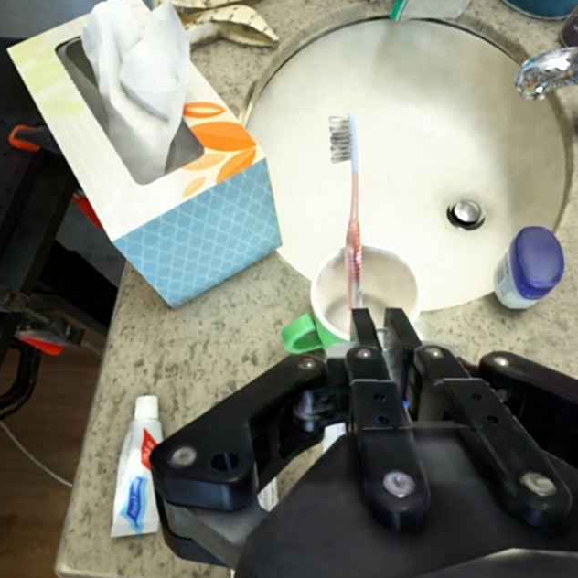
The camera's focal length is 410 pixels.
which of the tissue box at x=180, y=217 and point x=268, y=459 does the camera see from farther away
tissue box at x=180, y=217
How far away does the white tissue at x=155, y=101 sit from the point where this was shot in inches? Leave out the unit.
12.4
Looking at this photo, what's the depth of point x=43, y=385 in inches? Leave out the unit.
49.6
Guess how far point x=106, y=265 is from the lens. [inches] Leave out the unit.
55.7
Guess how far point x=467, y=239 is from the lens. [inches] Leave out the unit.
21.7
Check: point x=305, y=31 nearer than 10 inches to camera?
no
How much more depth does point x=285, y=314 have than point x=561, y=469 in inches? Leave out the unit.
11.4
